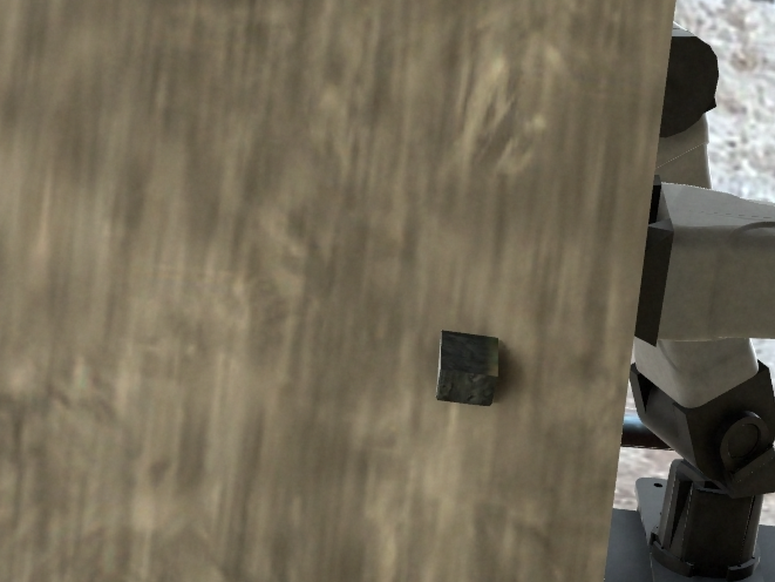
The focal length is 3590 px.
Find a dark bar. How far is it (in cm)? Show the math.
Location: (468, 366)
Endpoints: (465, 403), (471, 334)
Span in the image = √((471 − 465)² + (403 − 334)²) = 69 px
Physical span ≈ 2.9 cm
Distance from the camera = focal length × physical span / span in the image = 3590 × 2.9 / 69 = 150.9 cm
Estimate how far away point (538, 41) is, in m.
1.483
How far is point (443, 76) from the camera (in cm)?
148.1
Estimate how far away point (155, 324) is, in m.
1.478
